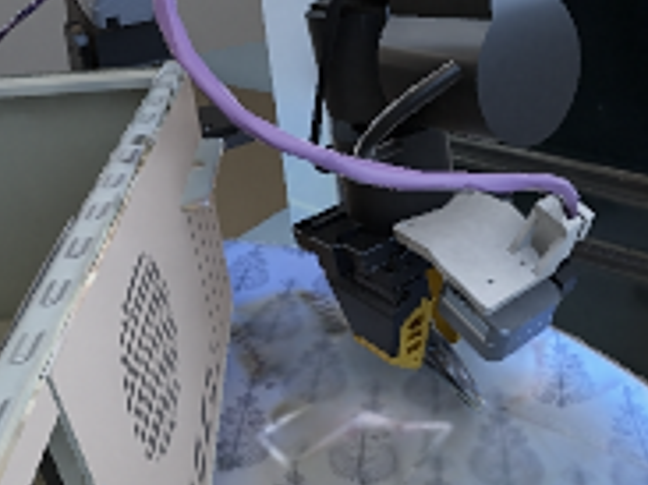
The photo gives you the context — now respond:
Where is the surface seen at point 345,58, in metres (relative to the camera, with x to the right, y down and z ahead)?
(0.012, -0.081, 0.293)

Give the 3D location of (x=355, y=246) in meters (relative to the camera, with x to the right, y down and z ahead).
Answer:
(0.019, 0.001, 0.328)

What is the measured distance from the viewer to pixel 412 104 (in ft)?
0.756

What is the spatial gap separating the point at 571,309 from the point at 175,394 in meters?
0.930

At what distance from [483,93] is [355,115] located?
0.088m

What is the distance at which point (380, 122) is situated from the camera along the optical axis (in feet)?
0.780

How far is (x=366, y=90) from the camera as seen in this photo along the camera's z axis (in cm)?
29.6

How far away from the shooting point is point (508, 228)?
300mm

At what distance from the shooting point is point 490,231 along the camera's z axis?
299 millimetres

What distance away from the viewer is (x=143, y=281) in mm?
268

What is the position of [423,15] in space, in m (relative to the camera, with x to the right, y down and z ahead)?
(0.040, -0.086, 0.249)

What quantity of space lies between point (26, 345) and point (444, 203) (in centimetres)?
20.0

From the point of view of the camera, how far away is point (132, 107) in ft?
1.354

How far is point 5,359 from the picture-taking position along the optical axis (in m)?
0.181

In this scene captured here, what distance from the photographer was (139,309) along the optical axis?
26.0 centimetres
